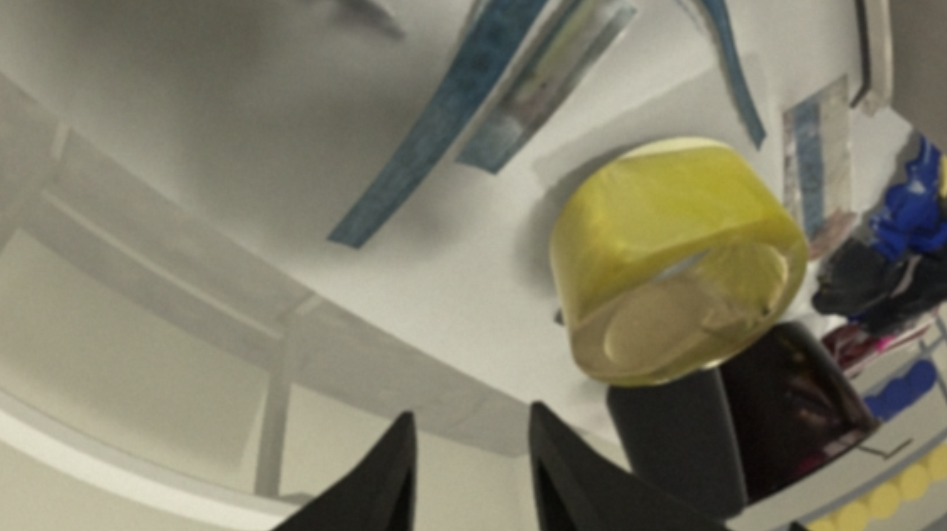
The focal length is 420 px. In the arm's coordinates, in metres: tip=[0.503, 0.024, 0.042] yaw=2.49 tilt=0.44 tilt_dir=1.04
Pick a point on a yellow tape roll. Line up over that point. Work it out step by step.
Yellow tape roll: pixel (698, 321)
Going straight down, the gripper lands at: (453, 232)
Gap right in the image ≈ 0.107 m
Gap up in the image ≈ -0.035 m
Image right, in the arm's axes = (cos(yaw), sin(yaw)) = (cos(2.49), sin(2.49)) = (-0.795, 0.606)
Image up, in the arm's axes = (-sin(yaw), cos(yaw)) = (-0.606, -0.795)
Move = gap right × image right + gap up × image up = 0.107 × (-0.795, 0.606) + (-0.035) × (-0.606, -0.795) = (-0.064, 0.093) m
Target = tip + move = (0.503, 0.024) + (-0.064, 0.093) = (0.439, 0.117) m
Distance to move = √((-0.064)² + 0.093²) = 0.113 m
Lined up to begin with (within 0.02 m)? 0.113 ≥ 0.02, so no
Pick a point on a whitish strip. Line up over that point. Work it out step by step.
Whitish strip: pixel (823, 205)
Going straight down, the gripper lands at: (453, 232)
Gap right in the image ≈ 0.193 m
Gap up in the image ≈ 0.006 m
Image right, in the arm's axes = (cos(yaw), sin(yaw)) = (cos(2.49), sin(2.49)) = (-0.795, 0.606)
Image up, in the arm's axes = (-sin(yaw), cos(yaw)) = (-0.606, -0.795)
Move = gap right × image right + gap up × image up = 0.193 × (-0.795, 0.606) + 0.006 × (-0.606, -0.795) = (-0.157, 0.112) m
Target = tip + move = (0.503, 0.024) + (-0.157, 0.112) = (0.346, 0.136) m
Distance to move = √((-0.157)² + 0.112²) = 0.193 m
Lined up to begin with (within 0.02 m)? 0.193 ≥ 0.02, so no
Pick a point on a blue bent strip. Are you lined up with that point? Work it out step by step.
Blue bent strip: pixel (507, 14)
Going straight down, the gripper lands at: (453, 232)
Gap right in the image ≈ 0.017 m
Gap up in the image ≈ 0.081 m
Image right, in the arm's axes = (cos(yaw), sin(yaw)) = (cos(2.49), sin(2.49)) = (-0.795, 0.606)
Image up, in the arm's axes = (-sin(yaw), cos(yaw)) = (-0.606, -0.795)
Move = gap right × image right + gap up × image up = 0.017 × (-0.795, 0.606) + 0.081 × (-0.606, -0.795) = (-0.063, -0.054) m
Target = tip + move = (0.503, 0.024) + (-0.063, -0.054) = (0.440, -0.030) m
Distance to move = √((-0.063)² + (-0.054)²) = 0.083 m
Lined up (within 0.02 m)? 0.083 ≥ 0.02, so no
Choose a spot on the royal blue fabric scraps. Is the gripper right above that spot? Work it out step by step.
Royal blue fabric scraps: pixel (915, 224)
Going straight down, the gripper lands at: (453, 232)
Gap right in the image ≈ 0.270 m
Gap up in the image ≈ 0.014 m
Image right, in the arm's axes = (cos(yaw), sin(yaw)) = (cos(2.49), sin(2.49)) = (-0.795, 0.606)
Image up, in the arm's axes = (-sin(yaw), cos(yaw)) = (-0.606, -0.795)
Move = gap right × image right + gap up × image up = 0.270 × (-0.795, 0.606) + 0.014 × (-0.606, -0.795) = (-0.223, 0.152) m
Target = tip + move = (0.503, 0.024) + (-0.223, 0.152) = (0.280, 0.176) m
Distance to move = √((-0.223)² + 0.152²) = 0.270 m
Lined up (within 0.02 m)? 0.270 ≥ 0.02, so no
